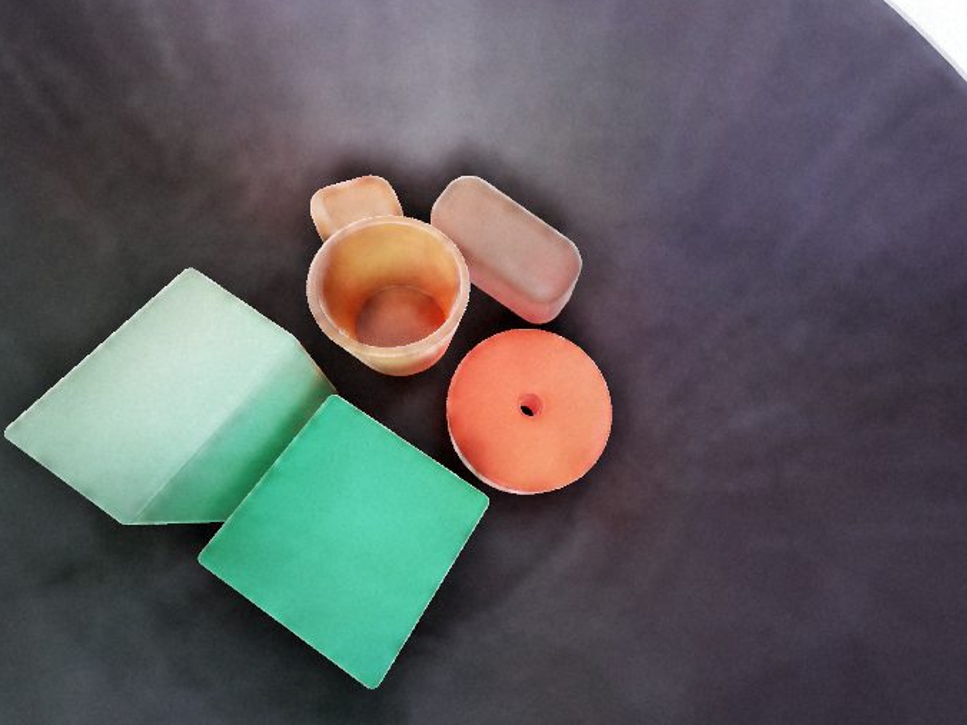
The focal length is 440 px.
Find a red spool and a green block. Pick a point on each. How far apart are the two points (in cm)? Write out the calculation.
Red spool: pixel (522, 466), depth ≈ 8.7 cm
Green block: pixel (345, 578), depth ≈ 6.7 cm
Difference in the image plane ≈ 3.0 cm
Depth difference = 8.7 - 6.7 = 2.0 cm
Distance = sqrt(difference in the image plane^2 + depth difference^2) = sqrt(3.0^2 + 2.0^2) = 3.6 cm
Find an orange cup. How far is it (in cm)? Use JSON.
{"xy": [391, 318], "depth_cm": 10.5}
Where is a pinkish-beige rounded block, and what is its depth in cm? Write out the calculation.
Position in the image: (465, 213)
Edges: (435, 201), (570, 296)
Size in pixels = sqrt((570 - 435)^2 + (296 - 201)^2) = 165 px
Real size ≈ 3.5 cm
Distance = focal length * real size / size in pixels = 440 * 3.5 / 165 = 9.3 cm
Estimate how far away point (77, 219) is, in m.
0.086
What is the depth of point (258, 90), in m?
0.095
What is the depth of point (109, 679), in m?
0.071
